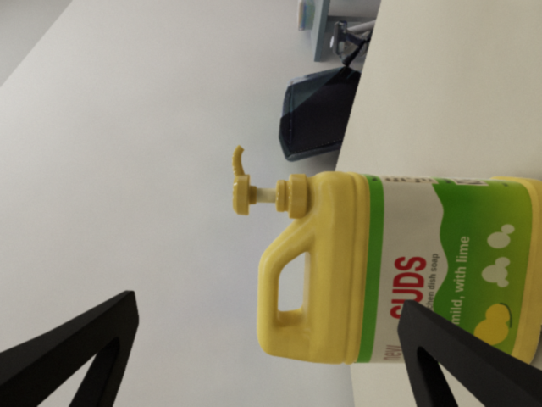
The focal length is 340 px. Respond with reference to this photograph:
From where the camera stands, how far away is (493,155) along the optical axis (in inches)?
12.24

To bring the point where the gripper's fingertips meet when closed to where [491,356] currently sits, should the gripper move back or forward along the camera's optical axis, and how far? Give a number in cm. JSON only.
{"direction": "back", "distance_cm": 4.0}

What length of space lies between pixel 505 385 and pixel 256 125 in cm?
126.9

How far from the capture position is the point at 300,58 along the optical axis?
1586 millimetres

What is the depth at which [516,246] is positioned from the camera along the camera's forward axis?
9.46 inches

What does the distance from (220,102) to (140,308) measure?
0.856 m

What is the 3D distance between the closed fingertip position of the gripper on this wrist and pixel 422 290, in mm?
171

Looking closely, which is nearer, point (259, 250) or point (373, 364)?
point (373, 364)

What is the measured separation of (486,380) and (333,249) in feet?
0.551

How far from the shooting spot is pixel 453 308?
246 millimetres

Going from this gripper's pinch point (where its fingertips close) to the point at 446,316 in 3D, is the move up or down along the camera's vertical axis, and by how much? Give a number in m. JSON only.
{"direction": "down", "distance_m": 0.047}

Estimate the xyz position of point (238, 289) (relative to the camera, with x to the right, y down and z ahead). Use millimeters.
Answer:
(-86, 227, 893)

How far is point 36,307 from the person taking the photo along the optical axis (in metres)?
0.847

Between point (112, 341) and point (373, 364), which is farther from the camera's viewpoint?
point (373, 364)

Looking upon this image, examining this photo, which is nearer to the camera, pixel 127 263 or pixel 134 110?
pixel 127 263

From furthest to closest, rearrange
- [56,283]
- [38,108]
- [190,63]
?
[190,63] > [38,108] > [56,283]

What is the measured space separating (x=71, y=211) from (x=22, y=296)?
10.57 inches

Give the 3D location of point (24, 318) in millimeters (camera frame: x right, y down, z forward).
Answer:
(-607, 282, 830)

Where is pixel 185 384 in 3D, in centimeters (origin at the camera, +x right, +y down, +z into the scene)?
(-19.2, 40.4, 75.5)

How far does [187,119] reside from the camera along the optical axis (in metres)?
1.295

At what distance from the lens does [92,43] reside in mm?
1603

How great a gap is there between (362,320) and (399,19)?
1.661 feet

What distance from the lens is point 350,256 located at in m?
0.239

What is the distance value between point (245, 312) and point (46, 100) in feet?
3.851

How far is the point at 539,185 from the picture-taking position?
0.804 feet

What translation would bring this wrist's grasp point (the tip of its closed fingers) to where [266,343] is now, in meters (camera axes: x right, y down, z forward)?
(-0.003, 0.076, 0.154)

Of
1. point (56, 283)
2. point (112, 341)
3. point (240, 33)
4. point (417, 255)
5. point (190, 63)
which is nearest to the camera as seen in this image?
point (112, 341)
